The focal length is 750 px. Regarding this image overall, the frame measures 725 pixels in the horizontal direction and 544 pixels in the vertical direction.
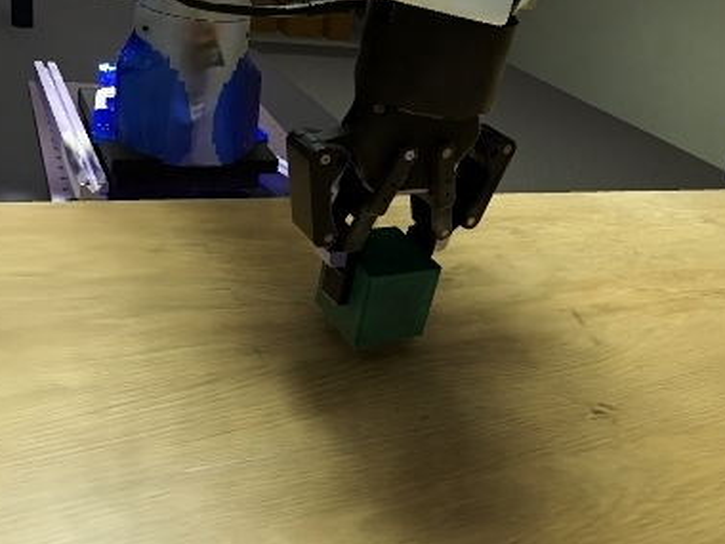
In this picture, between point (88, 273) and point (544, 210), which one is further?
point (544, 210)

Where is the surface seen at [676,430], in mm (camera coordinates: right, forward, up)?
(184, 446, -93)

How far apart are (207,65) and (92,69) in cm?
47.7

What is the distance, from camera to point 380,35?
0.357 metres

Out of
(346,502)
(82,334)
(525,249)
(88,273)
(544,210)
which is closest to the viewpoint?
(346,502)

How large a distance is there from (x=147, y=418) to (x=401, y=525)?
13.3 cm

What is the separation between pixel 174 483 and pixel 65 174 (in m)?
0.507

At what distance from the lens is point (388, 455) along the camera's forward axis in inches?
14.96

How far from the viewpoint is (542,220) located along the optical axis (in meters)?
0.688

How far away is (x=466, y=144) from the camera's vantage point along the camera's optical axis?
41.7 cm

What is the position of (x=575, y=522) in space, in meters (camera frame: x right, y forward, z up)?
(0.102, 0.365, -0.120)

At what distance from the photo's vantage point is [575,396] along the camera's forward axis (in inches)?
17.97

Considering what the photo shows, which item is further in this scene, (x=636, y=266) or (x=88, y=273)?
(x=636, y=266)

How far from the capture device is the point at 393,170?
1.279ft

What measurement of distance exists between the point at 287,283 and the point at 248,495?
190 millimetres

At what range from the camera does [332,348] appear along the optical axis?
451 mm

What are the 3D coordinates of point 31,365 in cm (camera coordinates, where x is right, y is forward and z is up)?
(-17.0, 38.6, -4.8)

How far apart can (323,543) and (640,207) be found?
56.6cm

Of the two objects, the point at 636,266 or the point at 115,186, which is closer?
the point at 636,266

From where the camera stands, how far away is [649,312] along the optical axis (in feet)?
1.873

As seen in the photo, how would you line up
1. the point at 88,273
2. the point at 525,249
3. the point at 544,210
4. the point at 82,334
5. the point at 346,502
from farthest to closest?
the point at 544,210 → the point at 525,249 → the point at 88,273 → the point at 82,334 → the point at 346,502

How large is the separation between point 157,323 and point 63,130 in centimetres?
43.9

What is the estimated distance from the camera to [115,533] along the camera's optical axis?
308 millimetres
